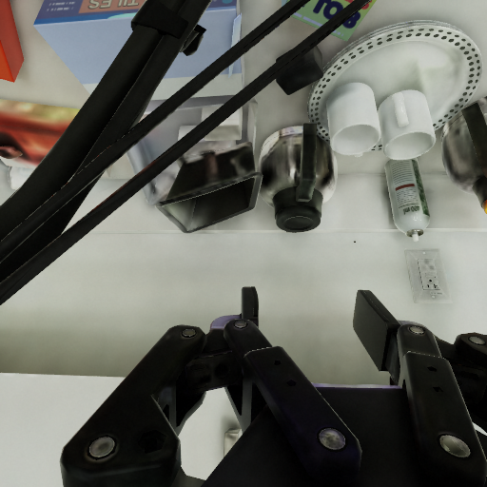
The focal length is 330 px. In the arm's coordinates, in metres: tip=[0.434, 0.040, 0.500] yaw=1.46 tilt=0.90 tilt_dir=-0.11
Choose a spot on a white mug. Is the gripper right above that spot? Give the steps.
White mug: at (399, 114)
Where the gripper would land: above the picture
Offset right in the picture ~ 0.195 m
Offset up in the picture ~ -0.203 m
Picture right, in the arm's axes = (cos(yaw), sin(yaw)) = (cos(1.46), sin(1.46)) = (0.111, 0.994)
Picture up, in the arm's axes = (-sin(yaw), cos(yaw)) = (-0.994, 0.111)
Move = offset right * picture right + offset up * picture up = 0.195 * (0.111, 0.994) + (-0.203) * (-0.994, 0.111) = (0.223, 0.171) m
Target = tip + move = (0.434, 0.040) + (0.223, 0.171) = (0.657, 0.211) m
Length of the move = sqrt(0.223**2 + 0.171**2) = 0.281 m
Lined up (within 0.02 m)? 0.281 >= 0.02, so no
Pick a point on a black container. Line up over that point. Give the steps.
Black container: at (219, 186)
Where the gripper would land: above the picture
Offset right in the picture ~ -0.077 m
Offset up in the picture ~ -0.318 m
Picture right, in the arm's axes = (cos(yaw), sin(yaw)) = (cos(1.46), sin(1.46)) = (0.111, 0.994)
Picture up, in the arm's axes = (-sin(yaw), cos(yaw)) = (-0.994, 0.111)
Move = offset right * picture right + offset up * picture up = -0.077 * (0.111, 0.994) + (-0.318) * (-0.994, 0.111) = (0.308, -0.112) m
Target = tip + move = (0.434, 0.040) + (0.308, -0.112) = (0.742, -0.072) m
Length of the move = sqrt(0.308**2 + (-0.112)**2) = 0.328 m
Already lined up (within 0.02 m)? 0.328 >= 0.02, so no
